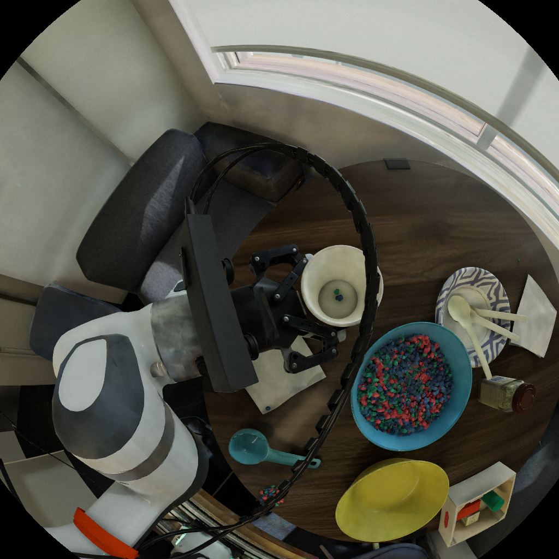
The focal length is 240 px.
The z-distance from the camera to the blue bowl at (463, 383) is 0.235 m.
Weighing pixel (102, 384) against the blue scoop at (255, 449) for camera distance, the nearer is pixel (102, 384).
The straight-line distance between the yellow bowl at (405, 500) and the blue bowl at (463, 383) is 0.238 m.
Along the camera's viewing axis, the napkin at (538, 317) is 0.247 m out.
